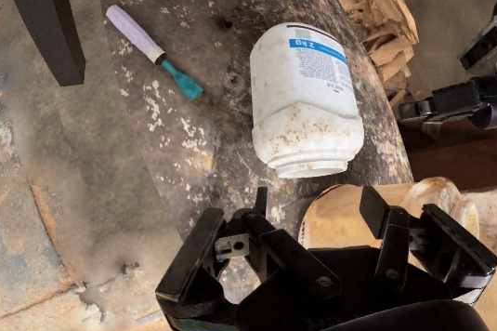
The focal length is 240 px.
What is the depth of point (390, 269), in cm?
7.1
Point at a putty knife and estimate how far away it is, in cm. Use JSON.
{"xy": [210, 104], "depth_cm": 28.1}
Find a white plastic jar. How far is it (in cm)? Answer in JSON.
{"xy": [299, 141], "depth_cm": 22.1}
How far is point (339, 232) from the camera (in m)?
0.267
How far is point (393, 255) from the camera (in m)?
0.078
